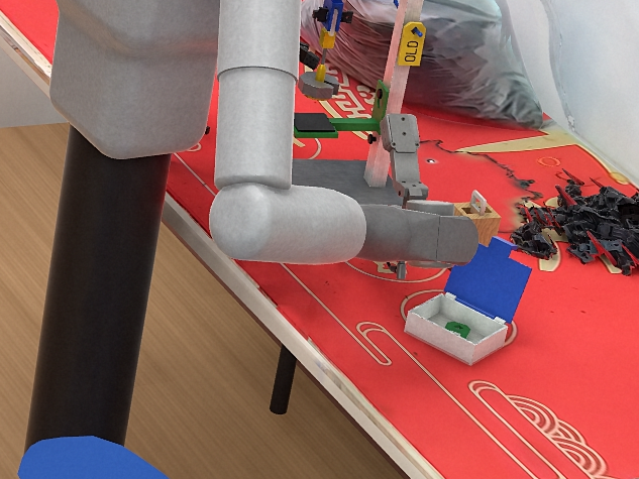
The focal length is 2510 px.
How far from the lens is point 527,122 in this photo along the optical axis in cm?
365.8

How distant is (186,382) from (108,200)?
1372mm

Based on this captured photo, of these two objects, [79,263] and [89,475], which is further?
[79,263]

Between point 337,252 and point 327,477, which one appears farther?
point 327,477

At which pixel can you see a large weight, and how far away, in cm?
[330,84], 329.3 cm

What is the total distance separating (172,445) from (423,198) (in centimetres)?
131.3

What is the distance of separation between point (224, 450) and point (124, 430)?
38.19 inches

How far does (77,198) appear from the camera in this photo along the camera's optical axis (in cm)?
308.7

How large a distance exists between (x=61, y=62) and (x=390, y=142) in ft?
1.35

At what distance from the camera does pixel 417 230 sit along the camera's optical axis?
2.90 metres

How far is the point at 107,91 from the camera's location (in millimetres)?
2970

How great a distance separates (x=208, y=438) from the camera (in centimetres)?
426.1

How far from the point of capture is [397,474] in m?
4.26

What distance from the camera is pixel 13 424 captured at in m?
4.20

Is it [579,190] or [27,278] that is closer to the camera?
[579,190]

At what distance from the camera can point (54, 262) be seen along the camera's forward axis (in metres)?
3.15

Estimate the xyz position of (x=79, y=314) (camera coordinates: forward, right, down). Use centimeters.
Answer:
(314.8, -30.1, 9.4)

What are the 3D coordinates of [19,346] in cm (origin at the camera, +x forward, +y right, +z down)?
(442.1, -52.8, 18.9)

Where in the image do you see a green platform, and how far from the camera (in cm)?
[308, 125], 331.0 cm

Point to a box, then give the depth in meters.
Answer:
(483,310), 3.078 meters
